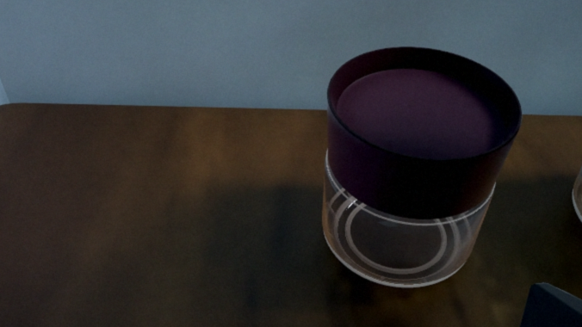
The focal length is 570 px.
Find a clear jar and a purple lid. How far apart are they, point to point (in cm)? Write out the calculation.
Clear jar: at (398, 258), depth ≈ 29.3 cm
Purple lid: at (434, 120), depth ≈ 28.4 cm
Difference across the image ≈ 7.1 cm
Depth difference = 29.3 - 28.4 = 0.9 cm
Distance = sqrt(difference across the image^2 + depth difference^2) = sqrt(7.1^2 + 0.9^2) = 7.2 cm
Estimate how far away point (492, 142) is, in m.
0.274
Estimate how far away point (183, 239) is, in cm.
34.0
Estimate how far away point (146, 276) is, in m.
0.320
